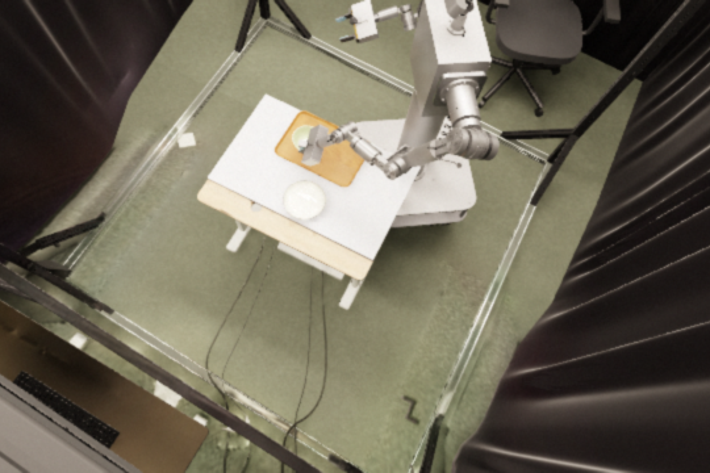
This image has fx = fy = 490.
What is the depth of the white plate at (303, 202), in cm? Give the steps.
Actual span ~ 17.7 cm
Opposite edges: (290, 214), (318, 185)
Apparent span = sqrt((318 - 290)**2 + (214 - 185)**2) = 40 px
Depth = focal length * actual span / apparent span = 490 * 17.7 / 40 = 216.8 cm
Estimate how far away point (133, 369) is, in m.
2.44
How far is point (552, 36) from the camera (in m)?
2.72
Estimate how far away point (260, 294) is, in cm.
261.1
